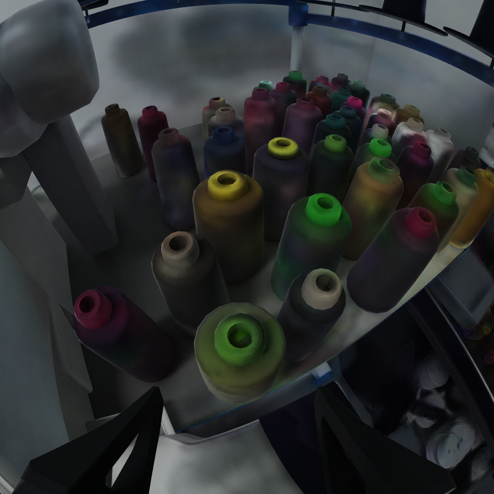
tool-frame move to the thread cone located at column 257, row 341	0.4 inches to the right, then 0.7 inches up, then 0.9 inches forward
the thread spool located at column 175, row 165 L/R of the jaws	left
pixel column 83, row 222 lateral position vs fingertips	7.4 inches to the left
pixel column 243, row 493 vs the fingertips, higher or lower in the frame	lower
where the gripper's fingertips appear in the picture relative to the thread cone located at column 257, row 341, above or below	below
